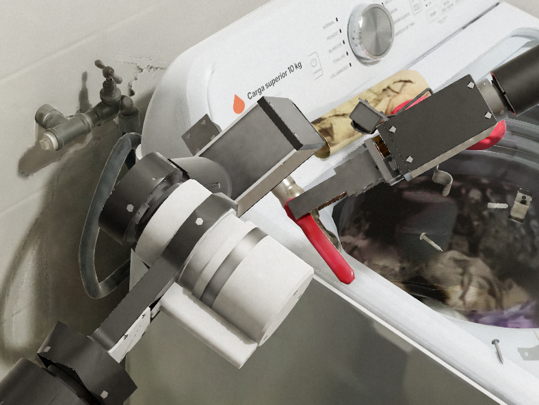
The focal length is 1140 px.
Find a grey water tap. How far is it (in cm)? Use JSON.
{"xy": [55, 123], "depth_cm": 139.4}
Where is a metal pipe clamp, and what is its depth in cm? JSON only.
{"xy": [437, 175], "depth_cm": 130.0}
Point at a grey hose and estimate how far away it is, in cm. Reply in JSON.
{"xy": [100, 290], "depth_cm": 143.7}
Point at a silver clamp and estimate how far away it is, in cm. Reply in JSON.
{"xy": [515, 215], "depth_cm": 127.1}
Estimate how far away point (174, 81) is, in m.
1.237
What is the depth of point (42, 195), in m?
1.503
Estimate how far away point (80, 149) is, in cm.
151.5
